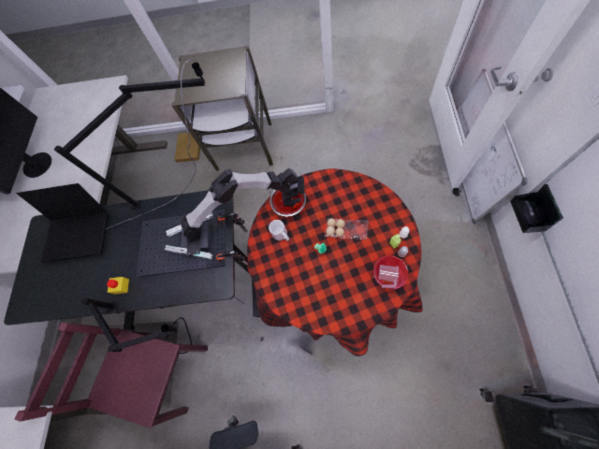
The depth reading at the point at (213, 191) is 1.37 m.
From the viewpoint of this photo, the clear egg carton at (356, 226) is 1.65 m away.
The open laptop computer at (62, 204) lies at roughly 1.65 m from the camera.
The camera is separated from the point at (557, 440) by 1.33 m.
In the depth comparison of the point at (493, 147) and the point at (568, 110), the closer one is the point at (568, 110).
